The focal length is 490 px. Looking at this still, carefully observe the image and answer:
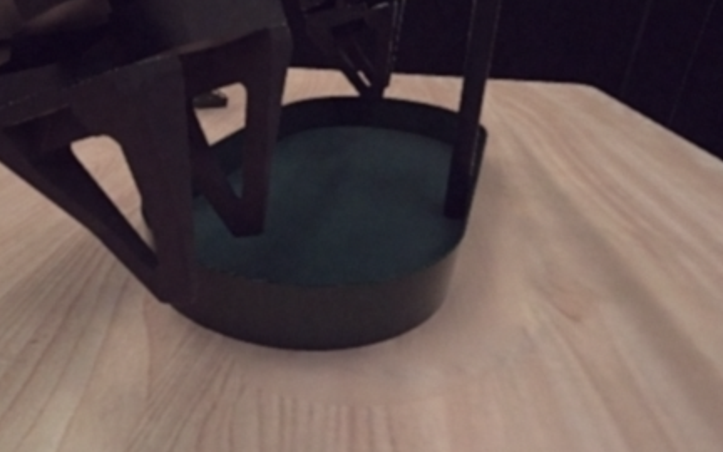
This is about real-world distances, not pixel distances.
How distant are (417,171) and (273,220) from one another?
128 millimetres

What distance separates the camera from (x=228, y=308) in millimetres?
181

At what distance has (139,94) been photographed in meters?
0.100

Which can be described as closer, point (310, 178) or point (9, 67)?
point (9, 67)

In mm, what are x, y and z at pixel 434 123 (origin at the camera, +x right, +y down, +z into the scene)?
(56, -87, 423)

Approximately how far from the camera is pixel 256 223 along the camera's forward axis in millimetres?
189

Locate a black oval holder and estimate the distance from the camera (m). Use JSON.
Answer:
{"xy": [350, 168], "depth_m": 0.353}

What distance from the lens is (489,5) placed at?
0.243 m

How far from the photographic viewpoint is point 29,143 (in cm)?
12.0

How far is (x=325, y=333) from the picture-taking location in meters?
0.186

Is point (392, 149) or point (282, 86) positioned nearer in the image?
point (282, 86)

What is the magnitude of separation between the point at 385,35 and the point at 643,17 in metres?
1.272

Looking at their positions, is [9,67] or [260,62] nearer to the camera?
[9,67]

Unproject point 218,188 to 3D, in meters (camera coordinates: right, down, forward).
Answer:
(-0.058, -0.015, 0.187)

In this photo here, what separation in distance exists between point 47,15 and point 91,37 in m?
0.058

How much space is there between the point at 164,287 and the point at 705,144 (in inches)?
68.28

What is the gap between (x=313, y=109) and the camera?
16.46 inches

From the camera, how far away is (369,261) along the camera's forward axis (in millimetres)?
246
